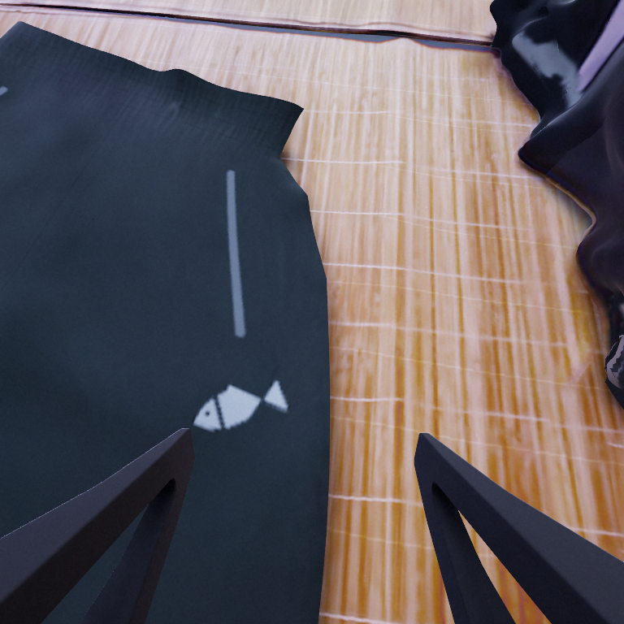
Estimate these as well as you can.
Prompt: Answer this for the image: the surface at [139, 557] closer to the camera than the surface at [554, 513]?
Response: Yes

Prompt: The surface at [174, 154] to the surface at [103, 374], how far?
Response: 19.2 cm

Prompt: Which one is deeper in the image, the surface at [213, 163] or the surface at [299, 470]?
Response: The surface at [213, 163]

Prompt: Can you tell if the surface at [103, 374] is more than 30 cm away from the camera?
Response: No

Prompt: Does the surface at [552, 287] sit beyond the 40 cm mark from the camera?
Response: No

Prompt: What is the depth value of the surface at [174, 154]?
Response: 26.8 cm

